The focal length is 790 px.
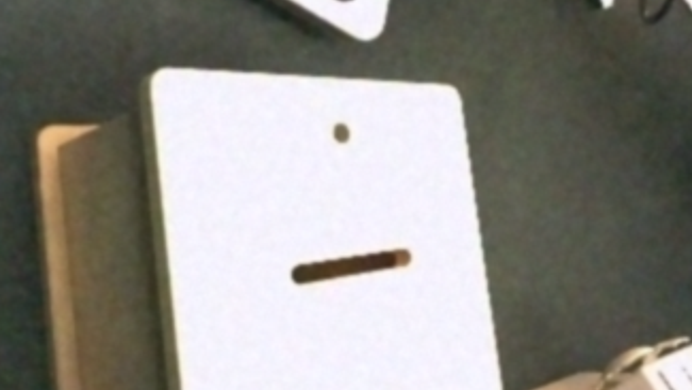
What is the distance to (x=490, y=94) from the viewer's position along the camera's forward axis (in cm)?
54.6

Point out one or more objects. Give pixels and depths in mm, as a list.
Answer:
- wooden box [209,342]: 270 mm

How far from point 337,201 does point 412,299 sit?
0.176ft

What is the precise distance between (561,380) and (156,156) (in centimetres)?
37.3

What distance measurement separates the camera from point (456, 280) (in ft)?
1.130

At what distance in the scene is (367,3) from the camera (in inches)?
17.22

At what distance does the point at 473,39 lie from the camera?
21.37 inches

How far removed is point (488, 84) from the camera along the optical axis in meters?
0.546

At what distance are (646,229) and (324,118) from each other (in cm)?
43.9

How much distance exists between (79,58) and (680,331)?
539 mm

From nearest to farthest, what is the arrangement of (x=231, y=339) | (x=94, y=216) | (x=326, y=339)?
1. (x=231, y=339)
2. (x=326, y=339)
3. (x=94, y=216)

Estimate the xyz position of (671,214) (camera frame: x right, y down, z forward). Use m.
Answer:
(0.297, 0.018, 0.685)

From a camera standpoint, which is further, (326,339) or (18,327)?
(18,327)

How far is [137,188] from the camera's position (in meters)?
0.295

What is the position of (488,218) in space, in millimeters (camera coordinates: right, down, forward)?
(97, 16, 527)

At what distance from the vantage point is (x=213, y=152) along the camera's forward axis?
0.280 m

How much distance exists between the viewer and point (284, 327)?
288mm

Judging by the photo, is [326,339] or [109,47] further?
[109,47]
